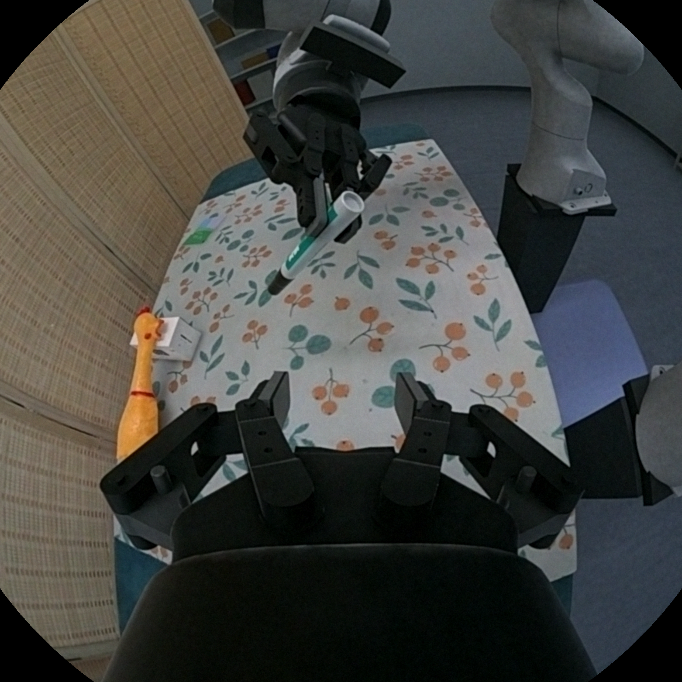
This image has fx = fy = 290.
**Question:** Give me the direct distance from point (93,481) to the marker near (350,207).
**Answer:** 70.3 cm or so.

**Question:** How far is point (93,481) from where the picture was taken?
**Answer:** It's 41.3 cm away.

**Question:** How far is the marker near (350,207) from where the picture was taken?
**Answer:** About 15.7 cm from the camera.

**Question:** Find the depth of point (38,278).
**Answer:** That's 37.9 cm.

